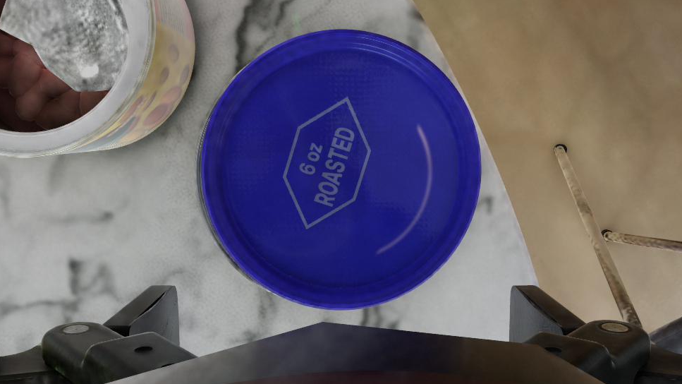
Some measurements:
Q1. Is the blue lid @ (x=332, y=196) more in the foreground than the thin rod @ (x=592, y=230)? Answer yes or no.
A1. Yes.

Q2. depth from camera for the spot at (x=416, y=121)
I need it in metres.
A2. 0.194 m.

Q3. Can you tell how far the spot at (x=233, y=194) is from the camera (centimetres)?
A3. 19.3 cm.

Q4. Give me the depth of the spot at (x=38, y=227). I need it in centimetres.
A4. 26.0 cm.

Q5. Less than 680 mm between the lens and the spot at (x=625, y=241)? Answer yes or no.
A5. No.

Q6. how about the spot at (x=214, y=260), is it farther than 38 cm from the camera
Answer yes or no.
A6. No.

